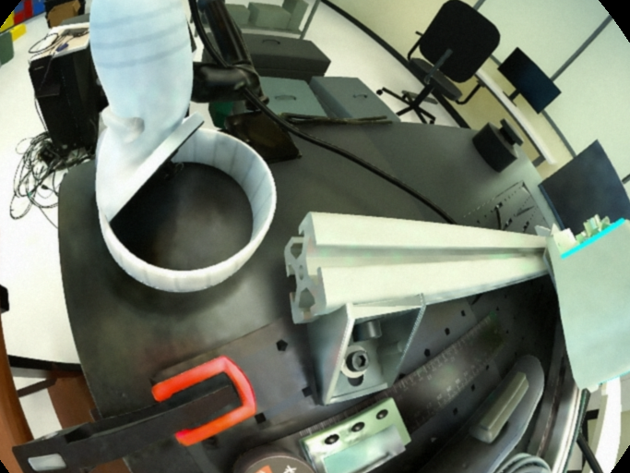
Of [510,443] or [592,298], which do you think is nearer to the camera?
[510,443]

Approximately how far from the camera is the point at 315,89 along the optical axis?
128.4 cm

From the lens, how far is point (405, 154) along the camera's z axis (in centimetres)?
25.0

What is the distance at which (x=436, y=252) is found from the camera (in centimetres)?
13.7

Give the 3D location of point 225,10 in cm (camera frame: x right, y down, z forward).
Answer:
(-6.1, -15.8, 12.6)

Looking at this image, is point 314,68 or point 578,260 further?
point 314,68

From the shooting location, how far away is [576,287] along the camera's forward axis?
0.13 metres

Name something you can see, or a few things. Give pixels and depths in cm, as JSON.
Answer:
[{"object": "black stepped cylinder", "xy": [495, 151], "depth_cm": 33.6}]

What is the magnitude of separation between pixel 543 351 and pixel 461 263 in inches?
9.01

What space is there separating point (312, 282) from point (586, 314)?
0.706 ft

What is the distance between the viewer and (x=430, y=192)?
0.24 metres

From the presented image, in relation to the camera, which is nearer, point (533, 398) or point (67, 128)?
point (533, 398)

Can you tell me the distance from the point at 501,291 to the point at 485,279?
0.11m

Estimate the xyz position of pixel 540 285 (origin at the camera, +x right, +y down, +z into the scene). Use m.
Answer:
(0.300, 0.061, 0.249)

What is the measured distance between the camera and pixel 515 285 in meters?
0.21

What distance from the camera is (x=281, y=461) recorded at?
6.7cm

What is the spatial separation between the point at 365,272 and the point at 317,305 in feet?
0.07

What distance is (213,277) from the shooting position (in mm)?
105
